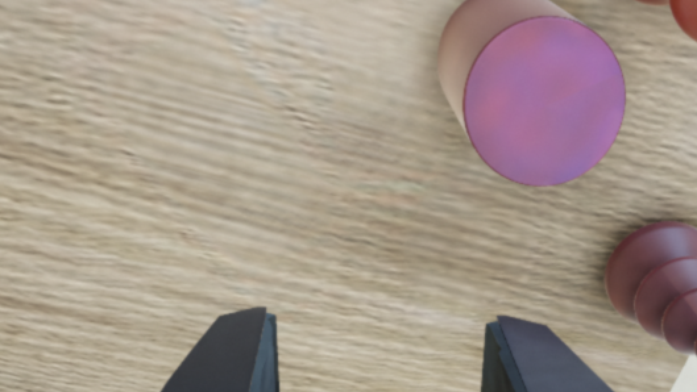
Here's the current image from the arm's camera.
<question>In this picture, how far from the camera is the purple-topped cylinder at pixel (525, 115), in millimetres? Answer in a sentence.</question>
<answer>The camera sees the purple-topped cylinder at pixel (525, 115) at a depth of 180 millimetres.</answer>
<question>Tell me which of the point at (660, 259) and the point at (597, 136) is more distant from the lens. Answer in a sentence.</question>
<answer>Between the point at (660, 259) and the point at (597, 136), the one lying at greater depth is the point at (660, 259).</answer>
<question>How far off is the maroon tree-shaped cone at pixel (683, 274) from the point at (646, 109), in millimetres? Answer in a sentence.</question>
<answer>A string stretched from the point at (646, 109) to the maroon tree-shaped cone at pixel (683, 274) would measure 47 millimetres.</answer>
